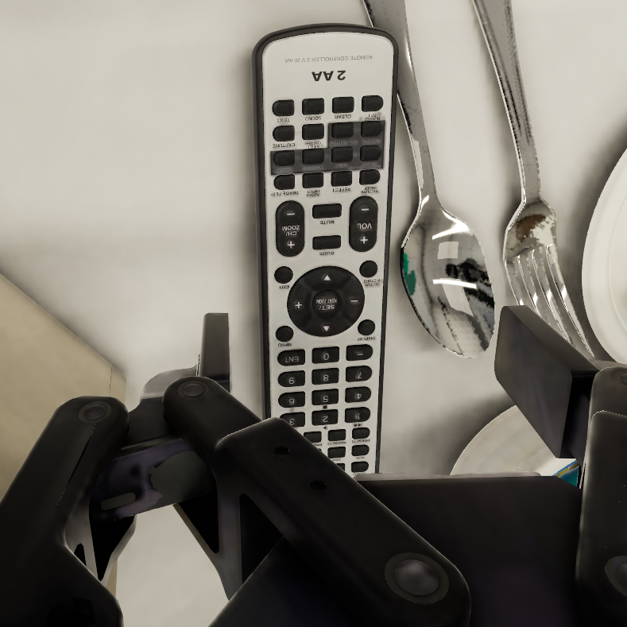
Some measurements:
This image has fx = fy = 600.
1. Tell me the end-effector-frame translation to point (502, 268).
Right 8.2 centimeters; down 1.7 centimeters; forward 9.5 centimeters.
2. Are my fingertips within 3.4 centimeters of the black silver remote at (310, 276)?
No.
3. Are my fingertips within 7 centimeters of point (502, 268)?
No.
